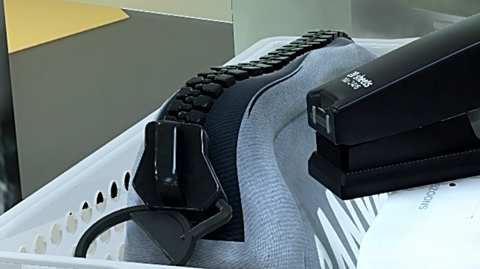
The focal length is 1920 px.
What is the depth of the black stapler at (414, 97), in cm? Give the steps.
Actual size ≈ 4.9 cm
Opposite edges: (404, 44), (431, 184)
Size in the image = sqrt((431 - 404)^2 + (184 - 44)^2) = 143 px
Distance from the camera = focal length * actual size / size in the image = 1920 * 4.9 / 143 = 65.8 cm
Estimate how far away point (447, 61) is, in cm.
63.7
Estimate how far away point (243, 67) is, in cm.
69.5
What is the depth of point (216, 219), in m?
0.626
